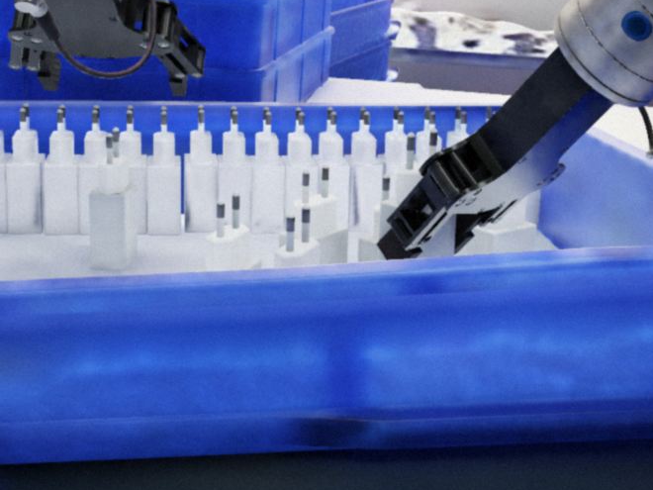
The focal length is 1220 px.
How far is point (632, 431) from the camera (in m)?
0.547
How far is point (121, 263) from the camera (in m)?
0.760
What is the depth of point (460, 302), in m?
0.527
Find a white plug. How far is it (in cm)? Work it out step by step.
Position in the image: (195, 215)
Edge pixels: (200, 105), (200, 232)
Span in pixels = 232 - 105 = 127 px
Actual span: about 8.9 cm
Distance = focal length * actual span / span in pixels = 1220 * 8.9 / 127 = 85.5 cm
